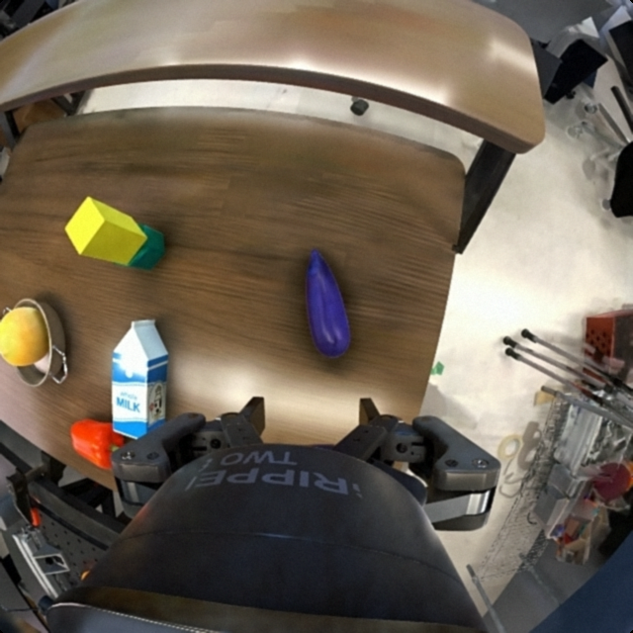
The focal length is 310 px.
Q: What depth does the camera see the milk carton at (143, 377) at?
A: 8.9in
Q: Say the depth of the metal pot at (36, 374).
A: 10.2in
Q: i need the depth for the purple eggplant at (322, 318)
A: 9.3in
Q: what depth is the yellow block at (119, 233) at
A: 7.3in
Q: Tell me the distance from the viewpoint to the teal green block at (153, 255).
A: 9.7in
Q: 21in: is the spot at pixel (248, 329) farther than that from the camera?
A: no
